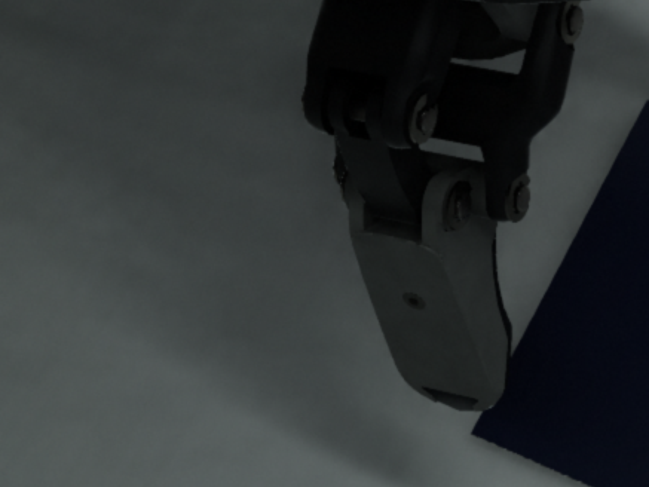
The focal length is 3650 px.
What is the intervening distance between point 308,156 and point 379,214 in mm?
120

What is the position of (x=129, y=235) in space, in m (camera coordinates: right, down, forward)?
(-0.040, -0.002, 0.754)

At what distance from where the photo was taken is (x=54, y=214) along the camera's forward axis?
756 millimetres

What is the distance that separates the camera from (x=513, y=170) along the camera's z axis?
2.119 feet

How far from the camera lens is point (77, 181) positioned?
76.1 centimetres

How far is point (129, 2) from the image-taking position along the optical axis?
0.790m

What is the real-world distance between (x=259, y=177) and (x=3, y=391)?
7.6cm

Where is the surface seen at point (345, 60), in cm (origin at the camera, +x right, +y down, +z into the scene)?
(0.4, -3.2, 63.0)

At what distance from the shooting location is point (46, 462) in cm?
72.1

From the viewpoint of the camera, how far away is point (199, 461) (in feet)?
2.374

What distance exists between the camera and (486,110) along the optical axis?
0.644 meters

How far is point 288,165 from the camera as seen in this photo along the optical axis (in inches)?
30.23

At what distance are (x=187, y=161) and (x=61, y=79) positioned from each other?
34 millimetres

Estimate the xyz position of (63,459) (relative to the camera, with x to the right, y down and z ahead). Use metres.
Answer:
(-0.052, 0.043, 0.721)

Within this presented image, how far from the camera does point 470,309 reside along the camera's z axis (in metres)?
0.658
